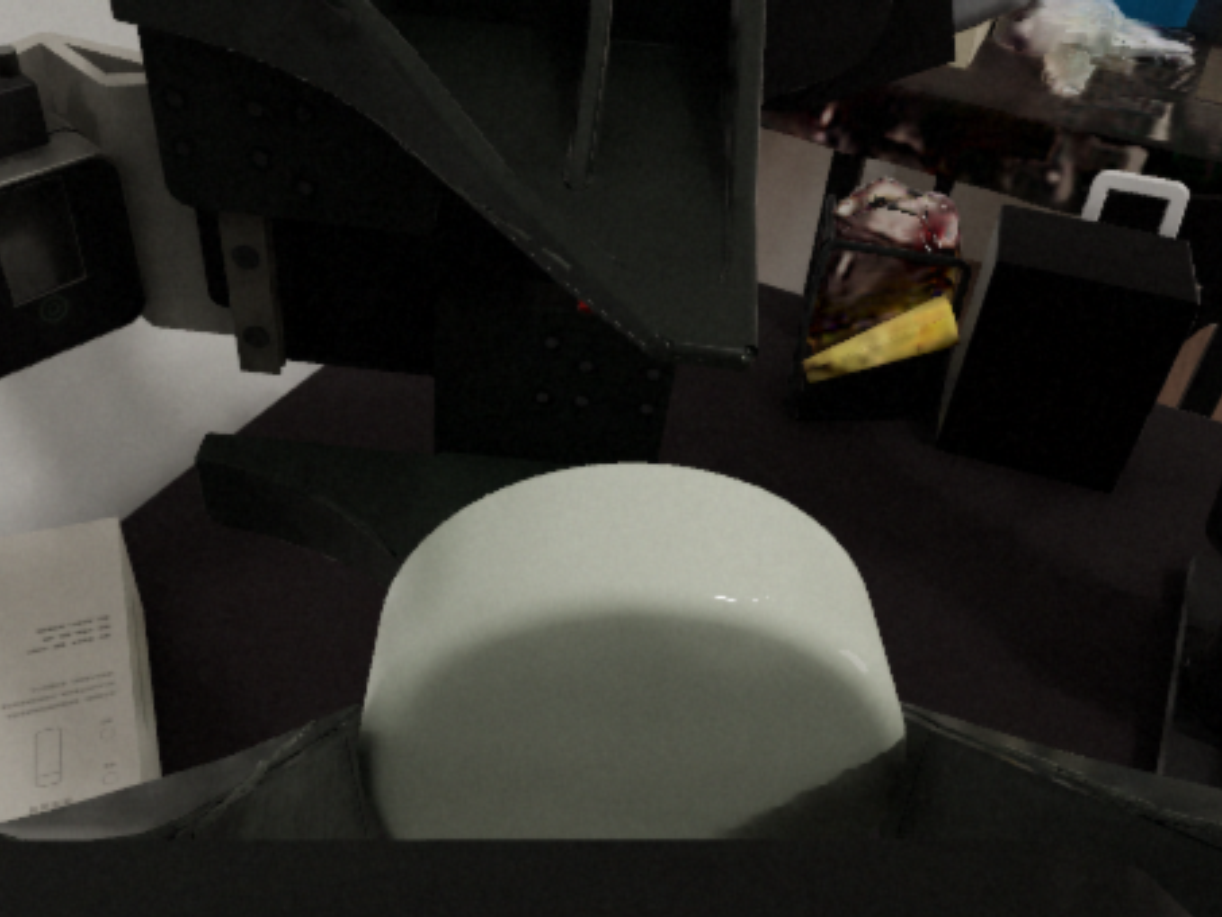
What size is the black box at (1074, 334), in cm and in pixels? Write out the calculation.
Real size ≈ 18.9 cm
Opposite edges: (1030, 474), (1127, 172)
Size in pixels = sqrt((1127 - 1030)^2 + (474 - 172)^2) = 317 px
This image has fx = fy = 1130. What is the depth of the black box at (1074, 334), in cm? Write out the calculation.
Depth = focal length * real size / size in pixels = 1130 * 18.9 / 317 = 67.4 cm
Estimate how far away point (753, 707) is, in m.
0.114
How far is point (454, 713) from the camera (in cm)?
11.5
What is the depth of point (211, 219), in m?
0.230
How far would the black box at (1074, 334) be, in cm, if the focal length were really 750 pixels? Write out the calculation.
Depth = focal length * real size / size in pixels = 750 * 18.9 / 317 = 44.7 cm
